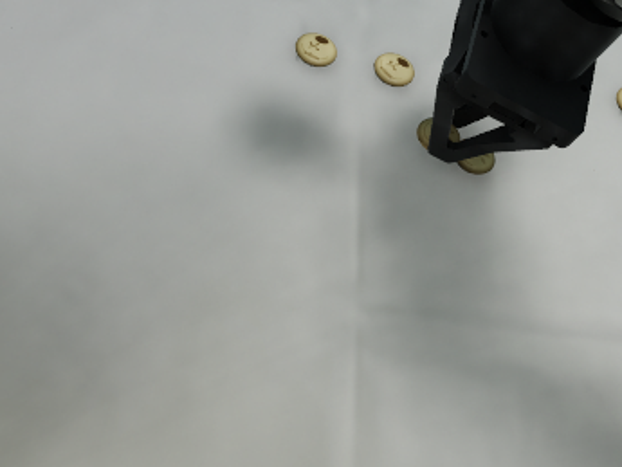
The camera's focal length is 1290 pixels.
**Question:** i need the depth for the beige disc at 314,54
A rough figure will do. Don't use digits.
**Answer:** Seventy-five centimetres

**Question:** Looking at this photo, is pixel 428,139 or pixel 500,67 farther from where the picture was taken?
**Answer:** Pixel 428,139

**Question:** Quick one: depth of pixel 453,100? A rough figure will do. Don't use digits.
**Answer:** Sixty-three centimetres

